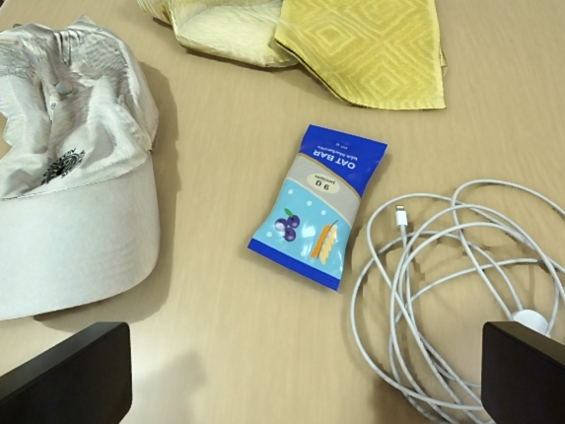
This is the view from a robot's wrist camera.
### Could you estimate how far pixel <388, 250> is from the camera?
a) 266 millimeters b) 543 millimeters
a

### In three-dimensional space, how far apart are the blue snack packet near <319, 195> and the white cap near <109, 122>?
a) 164 millimeters b) 80 millimeters
a

### Measure how far pixel <502, 125> and pixel <287, 339> are from each other.
a) 817 millimeters b) 283 millimeters c) 167 millimeters d) 481 millimeters
b

